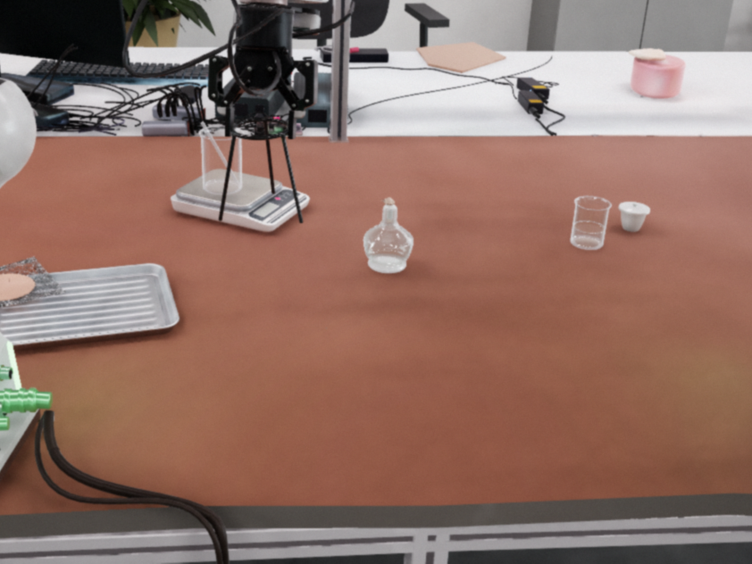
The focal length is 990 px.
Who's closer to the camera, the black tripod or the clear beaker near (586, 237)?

the black tripod

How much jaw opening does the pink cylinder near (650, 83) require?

about 0.12 m

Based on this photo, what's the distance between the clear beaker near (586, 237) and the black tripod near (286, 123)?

about 0.54 m

